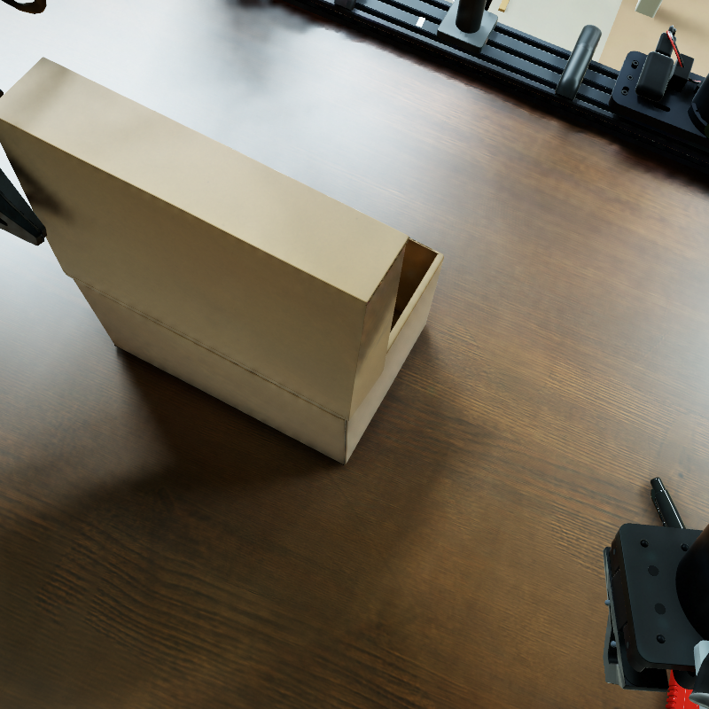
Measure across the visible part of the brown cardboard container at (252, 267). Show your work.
Actual size ≈ 24.7 cm
Opposite edges: (8, 158), (402, 364)
Apparent size = √((402 - 8)² + (364 - 158)²) = 445 px
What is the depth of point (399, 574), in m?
0.515
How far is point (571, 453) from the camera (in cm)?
56.9
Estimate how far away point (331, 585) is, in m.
0.507
